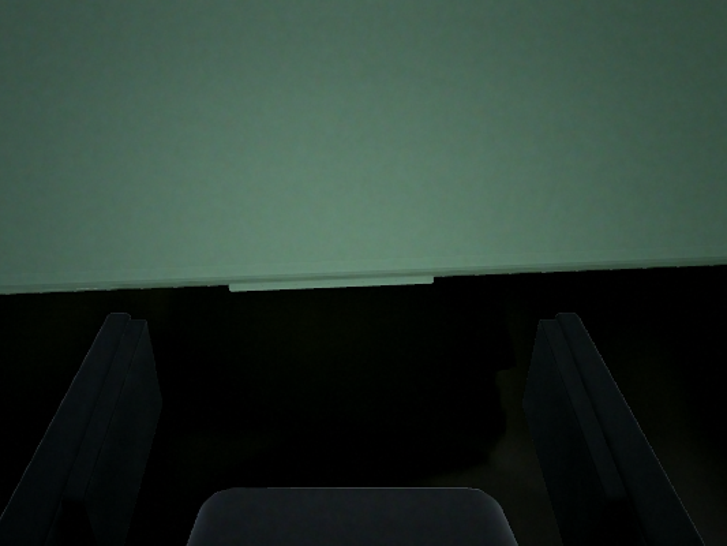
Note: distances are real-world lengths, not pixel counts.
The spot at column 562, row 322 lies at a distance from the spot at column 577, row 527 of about 3.6cm.
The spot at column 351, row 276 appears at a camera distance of 13.5cm.
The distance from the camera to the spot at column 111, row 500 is 11.0cm.
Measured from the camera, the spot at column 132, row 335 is 12.7cm away.
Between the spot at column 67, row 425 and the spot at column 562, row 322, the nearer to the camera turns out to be the spot at column 67, row 425.
